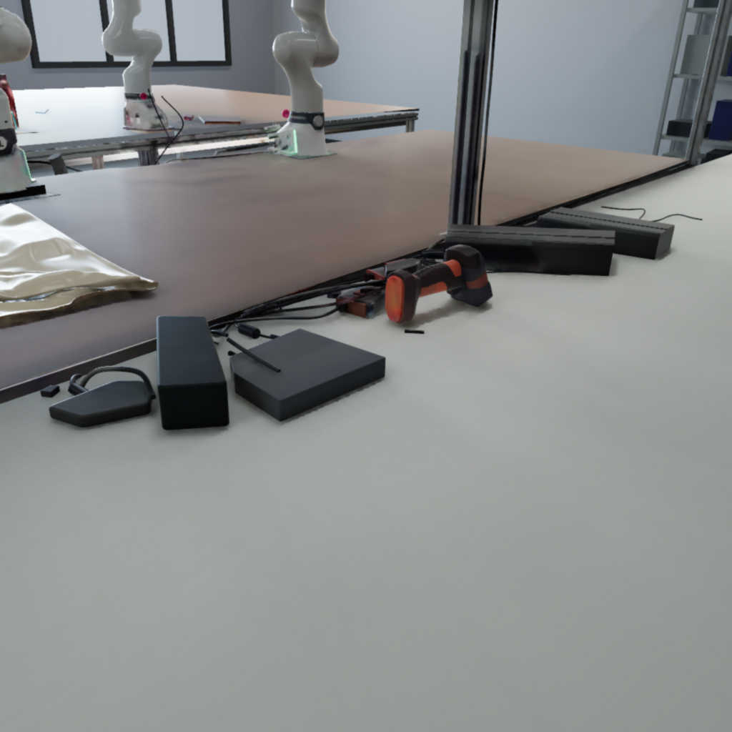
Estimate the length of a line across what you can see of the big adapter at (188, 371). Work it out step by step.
Real size ≈ 7.0 cm
Edge pixels: (156, 373), (222, 369)
Apparent size = sqrt((222 - 156)^2 + (373 - 369)^2) = 66 px
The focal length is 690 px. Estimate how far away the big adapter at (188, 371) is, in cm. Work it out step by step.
Depth = focal length * real size / apparent size = 690 * 7.0 / 66 = 73.2 cm
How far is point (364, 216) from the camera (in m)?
1.60
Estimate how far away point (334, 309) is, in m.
1.04
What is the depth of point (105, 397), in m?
0.77
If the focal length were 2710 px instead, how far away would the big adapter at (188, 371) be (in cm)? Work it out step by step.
Depth = focal length * real size / apparent size = 2710 * 7.0 / 66 = 287.4 cm
